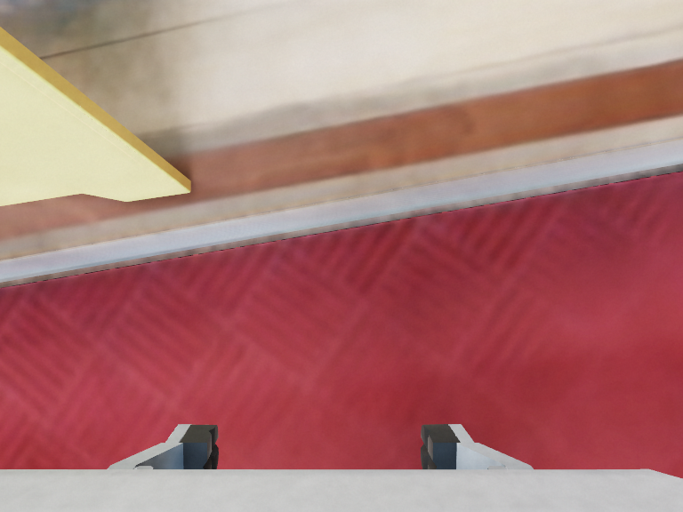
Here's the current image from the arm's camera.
<question>Depth to the point at 257,486, please. Answer in cm.</question>
<answer>11.0 centimetres</answer>
<question>What distance is there between the point at 172,292 and the point at 257,486, in cm?</question>
<answer>48.8 centimetres</answer>
<question>is the point at 172,292 closer than 90 centimetres to the camera
Write 1 for yes and 0 for no.</question>
<answer>1</answer>
<question>Looking at this photo, what's the depth of the point at 298,84, in cm?</question>
<answer>41.9 centimetres</answer>
<question>Which object has the greater depth, the point at 622,8 or the point at 574,484?</question>
<answer>the point at 622,8</answer>
<question>What is the depth value of the point at 7,266, in cm?</question>
<answer>46.0 centimetres</answer>
<question>please estimate depth for the point at 423,395
Answer in cm.</question>
<answer>53.3 centimetres</answer>
<question>how far between the point at 7,266 and the point at 298,84
Answer in cm.</question>
<answer>36.7 centimetres</answer>
